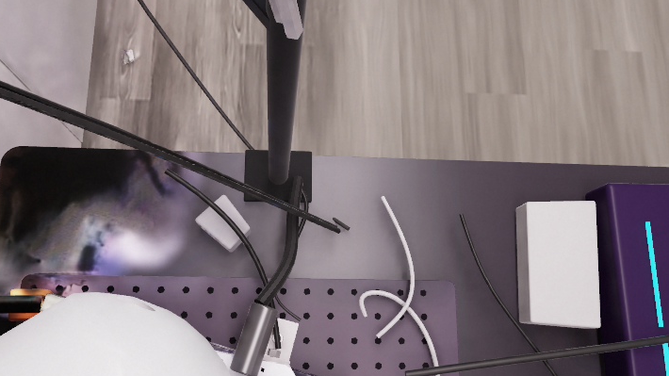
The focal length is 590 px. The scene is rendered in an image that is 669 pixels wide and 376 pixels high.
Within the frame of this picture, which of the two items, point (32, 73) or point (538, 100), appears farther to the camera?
point (538, 100)

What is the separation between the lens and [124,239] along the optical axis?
635 millimetres

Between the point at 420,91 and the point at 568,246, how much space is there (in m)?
1.03

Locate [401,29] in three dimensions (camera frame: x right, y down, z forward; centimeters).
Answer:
(19.1, -44.8, 166.3)

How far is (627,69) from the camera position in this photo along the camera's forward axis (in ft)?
5.61

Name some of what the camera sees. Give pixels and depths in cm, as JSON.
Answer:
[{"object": "cord", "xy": [256, 346], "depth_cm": 51.8}]

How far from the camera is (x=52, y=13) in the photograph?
1175 mm

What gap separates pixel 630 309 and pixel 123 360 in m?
0.58

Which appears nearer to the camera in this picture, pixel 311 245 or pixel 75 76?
pixel 311 245

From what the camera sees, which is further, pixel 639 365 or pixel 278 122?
pixel 639 365

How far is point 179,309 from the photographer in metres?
0.61

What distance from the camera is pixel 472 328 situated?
2.141 ft

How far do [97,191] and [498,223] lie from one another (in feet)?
1.49

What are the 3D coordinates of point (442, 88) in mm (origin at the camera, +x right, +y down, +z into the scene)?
(300, -278, 1632)

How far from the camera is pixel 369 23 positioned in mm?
1657

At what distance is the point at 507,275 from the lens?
0.67m

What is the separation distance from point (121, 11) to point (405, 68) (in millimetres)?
790

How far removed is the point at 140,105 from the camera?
1530 millimetres
